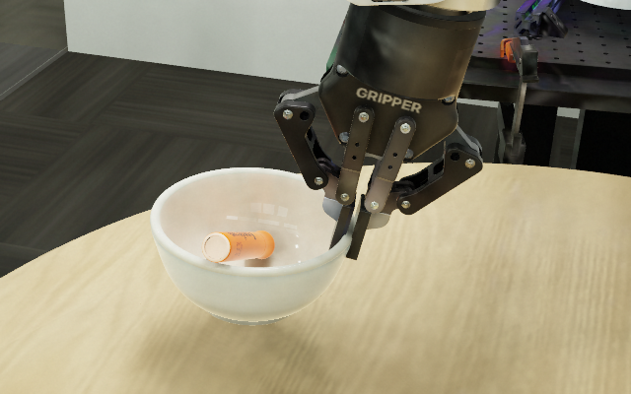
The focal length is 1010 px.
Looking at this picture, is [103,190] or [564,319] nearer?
[564,319]

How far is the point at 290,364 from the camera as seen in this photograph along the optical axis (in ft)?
2.21

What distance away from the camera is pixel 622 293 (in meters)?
0.76

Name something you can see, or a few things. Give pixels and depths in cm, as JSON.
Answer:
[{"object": "orange marker", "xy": [224, 242], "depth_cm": 59.0}]

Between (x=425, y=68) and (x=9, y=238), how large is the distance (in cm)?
178.7

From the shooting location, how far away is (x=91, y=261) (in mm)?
775

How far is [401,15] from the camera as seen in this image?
1.768ft

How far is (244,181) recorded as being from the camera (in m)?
0.71

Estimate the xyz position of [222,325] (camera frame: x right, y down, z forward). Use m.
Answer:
(-0.065, 0.090, 0.709)

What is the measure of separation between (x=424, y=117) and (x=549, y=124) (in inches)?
61.48

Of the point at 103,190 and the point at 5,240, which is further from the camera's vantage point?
the point at 103,190

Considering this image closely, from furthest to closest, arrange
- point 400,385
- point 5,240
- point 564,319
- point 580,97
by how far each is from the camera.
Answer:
point 5,240 → point 580,97 → point 564,319 → point 400,385

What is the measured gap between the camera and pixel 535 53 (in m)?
0.94

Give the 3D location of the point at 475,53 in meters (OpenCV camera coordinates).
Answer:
(0.162, -0.145, 1.026)

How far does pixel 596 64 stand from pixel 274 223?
454mm

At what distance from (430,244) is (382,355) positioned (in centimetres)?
15.3

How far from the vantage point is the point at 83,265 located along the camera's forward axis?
0.77m

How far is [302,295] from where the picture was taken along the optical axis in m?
0.62
